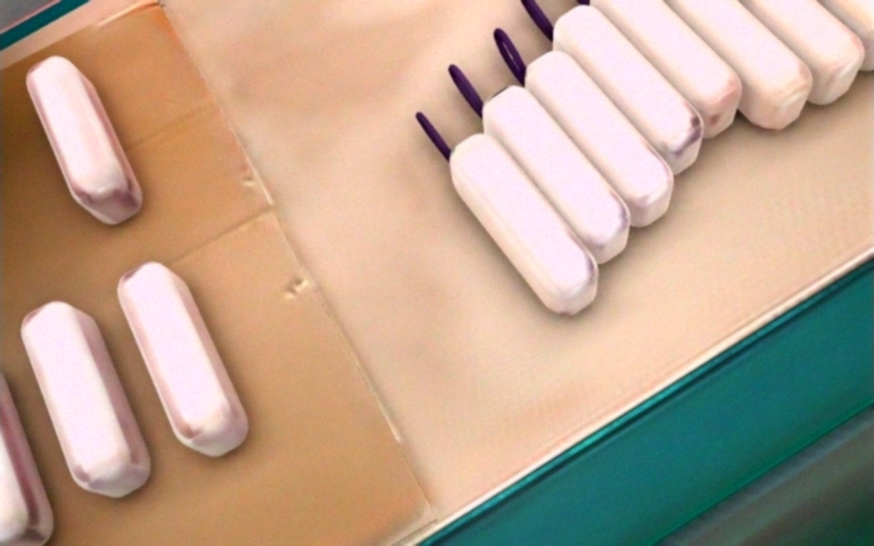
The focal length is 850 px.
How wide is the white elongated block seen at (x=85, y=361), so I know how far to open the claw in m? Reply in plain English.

The physical width of the white elongated block seen at (x=85, y=361) comes out to 0.039 m.

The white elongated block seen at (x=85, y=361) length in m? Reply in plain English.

The physical length of the white elongated block seen at (x=85, y=361) comes to roughly 0.109 m.

